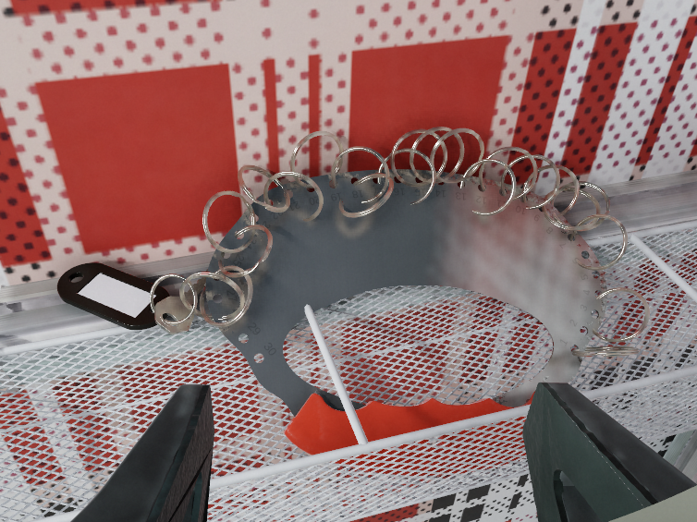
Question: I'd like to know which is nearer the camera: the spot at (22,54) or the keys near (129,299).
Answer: spot at (22,54)

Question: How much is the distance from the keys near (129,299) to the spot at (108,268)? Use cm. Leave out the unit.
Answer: 2

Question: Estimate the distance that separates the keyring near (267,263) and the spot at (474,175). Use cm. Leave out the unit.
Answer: 11

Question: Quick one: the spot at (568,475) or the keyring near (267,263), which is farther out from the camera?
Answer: keyring near (267,263)

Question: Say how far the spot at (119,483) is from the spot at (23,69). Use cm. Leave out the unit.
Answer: 17

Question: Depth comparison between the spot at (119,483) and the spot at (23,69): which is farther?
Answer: spot at (23,69)

